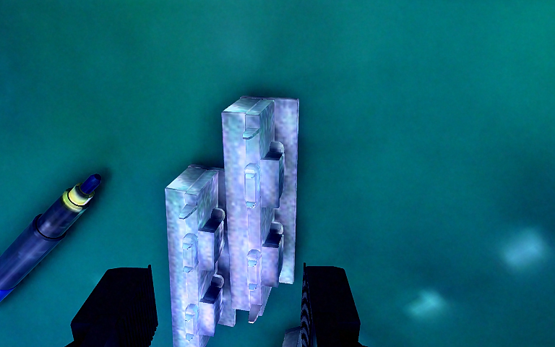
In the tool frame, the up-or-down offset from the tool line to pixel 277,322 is 3 inches down.
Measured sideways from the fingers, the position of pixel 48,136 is 4 inches to the left.
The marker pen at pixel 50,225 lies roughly 5 inches from the fingertips.
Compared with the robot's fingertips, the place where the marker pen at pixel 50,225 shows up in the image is higher.
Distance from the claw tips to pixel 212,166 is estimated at 4 inches.
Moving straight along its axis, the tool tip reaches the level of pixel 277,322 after 3 inches.
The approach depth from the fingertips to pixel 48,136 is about 4 inches.
